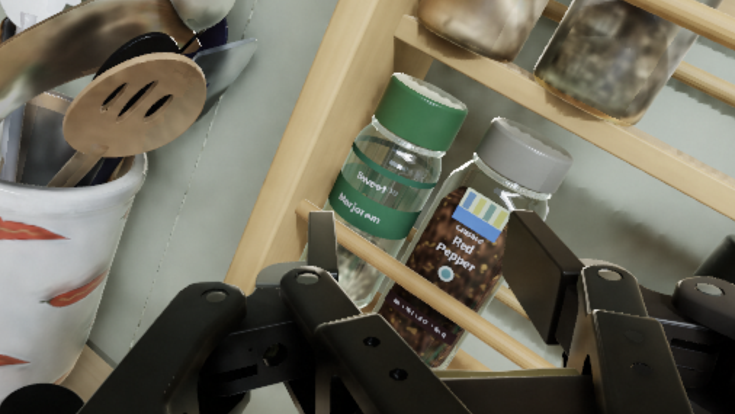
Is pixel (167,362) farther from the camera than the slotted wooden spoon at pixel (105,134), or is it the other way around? the slotted wooden spoon at pixel (105,134)
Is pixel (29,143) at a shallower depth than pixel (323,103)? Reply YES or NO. NO
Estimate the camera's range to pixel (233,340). 113 millimetres
